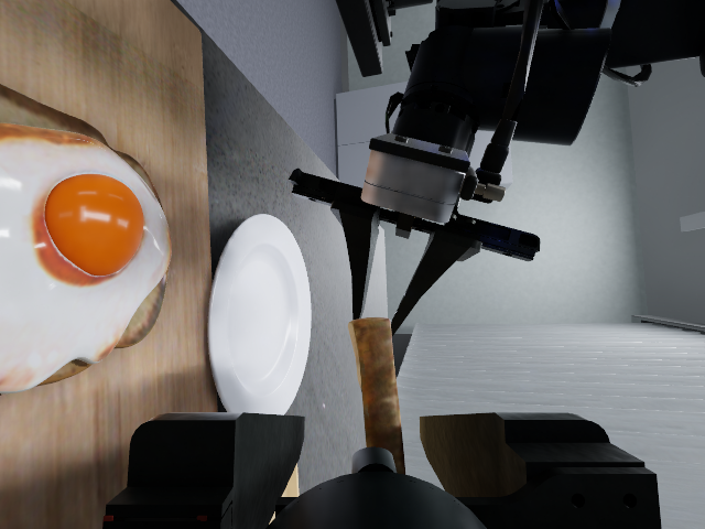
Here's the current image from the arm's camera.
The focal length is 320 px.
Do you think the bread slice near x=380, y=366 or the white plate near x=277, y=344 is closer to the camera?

bread slice

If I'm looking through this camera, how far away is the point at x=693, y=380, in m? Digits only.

1.374

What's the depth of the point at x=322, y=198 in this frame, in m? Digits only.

0.232

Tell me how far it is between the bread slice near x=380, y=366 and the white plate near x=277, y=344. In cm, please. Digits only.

24.4

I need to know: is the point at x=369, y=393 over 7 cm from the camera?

yes

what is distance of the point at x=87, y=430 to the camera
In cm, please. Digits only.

14.9

